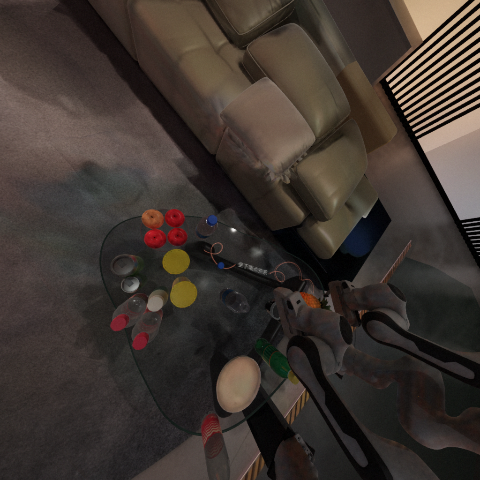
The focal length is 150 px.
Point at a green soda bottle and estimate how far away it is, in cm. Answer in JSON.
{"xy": [279, 365], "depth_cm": 51.3}
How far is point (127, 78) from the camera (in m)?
0.983
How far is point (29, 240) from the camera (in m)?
0.708
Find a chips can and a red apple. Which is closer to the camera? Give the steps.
Chips can: pixel (171, 265), depth ~ 40.9 cm
Red apple: pixel (170, 219), depth ~ 54.4 cm
Depths: 40.9 < 54.4
Closer to the camera: chips can
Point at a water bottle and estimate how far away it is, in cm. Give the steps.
Location: (123, 313)
Edges: (121, 304), (138, 321)
Span in pixels = sqrt((138 - 121)**2 + (321 - 304)**2) = 24 px
Physical span ~ 6.2 cm
Distance from the camera = focal length * physical span / span in pixels = 150 * 6.2 / 24 = 38.8 cm
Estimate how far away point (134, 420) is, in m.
0.760
